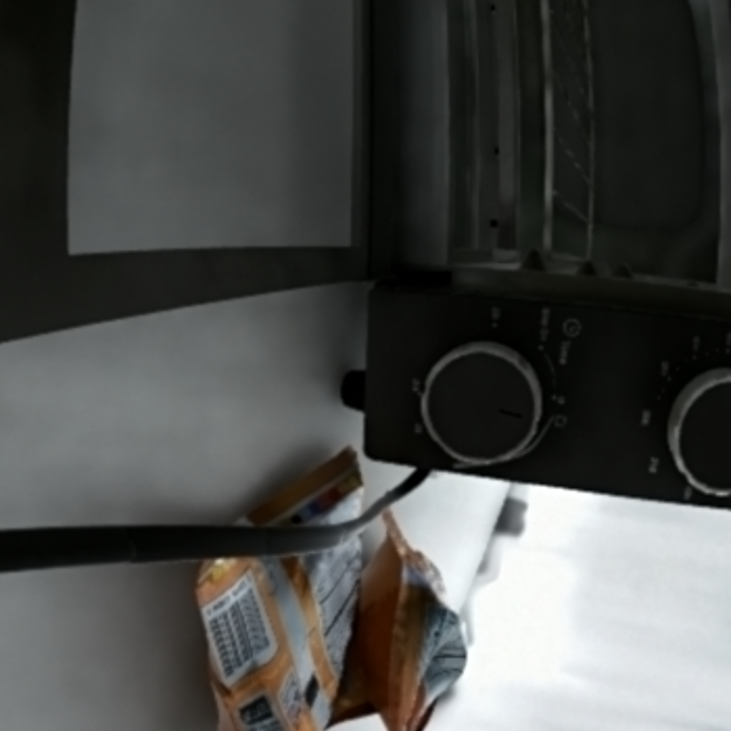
camera to pixel (132, 299) distance pls
In centimetres, please. 9 centimeters
how far is it pixel (525, 404) to the black power cord located at (40, 548)
In centimetres, please. 15 centimeters
Tell me if the black power cord located at (40, 548) is nearer to the camera than 2.8 centimeters. Return a boolean. false
Which one is deeper in the image, pixel (525, 404) or the orange snack bag located at (395, 633)? the orange snack bag located at (395, 633)
the depth at pixel (230, 374) in centimetres? 18 centimeters
how far past pixel (684, 420) is pixel (427, 598), depth-wise
In centimetres, please. 9 centimeters
Please determine how far apart the orange snack bag located at (395, 633) and pixel (132, 299) are. In centimetres, please. 20 centimeters
